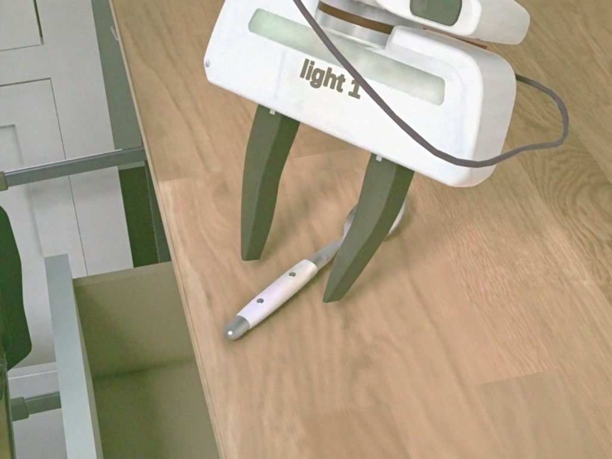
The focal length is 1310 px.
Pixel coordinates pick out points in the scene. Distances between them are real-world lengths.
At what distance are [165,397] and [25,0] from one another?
24.41 inches

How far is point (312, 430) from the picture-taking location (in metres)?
0.721

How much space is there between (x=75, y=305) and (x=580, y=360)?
378 millimetres

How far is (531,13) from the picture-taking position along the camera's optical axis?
42.48 inches

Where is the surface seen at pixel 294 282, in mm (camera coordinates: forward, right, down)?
(802, -7, 33)

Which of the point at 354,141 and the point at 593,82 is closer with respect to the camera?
the point at 354,141

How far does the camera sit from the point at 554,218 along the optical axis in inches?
33.90

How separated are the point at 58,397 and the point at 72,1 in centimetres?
48.4

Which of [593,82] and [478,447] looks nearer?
[478,447]

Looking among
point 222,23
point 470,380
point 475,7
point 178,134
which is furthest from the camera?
point 178,134

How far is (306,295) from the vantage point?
0.810 meters

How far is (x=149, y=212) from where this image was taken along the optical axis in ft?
7.880

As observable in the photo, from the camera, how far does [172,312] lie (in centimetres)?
102.5

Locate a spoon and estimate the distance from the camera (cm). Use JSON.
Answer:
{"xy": [256, 306], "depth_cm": 78.6}

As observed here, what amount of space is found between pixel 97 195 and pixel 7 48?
0.234m

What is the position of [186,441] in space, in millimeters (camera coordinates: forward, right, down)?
(988, -91, 161)

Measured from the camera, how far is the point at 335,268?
2.541ft

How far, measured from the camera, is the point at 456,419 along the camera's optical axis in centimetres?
72.3
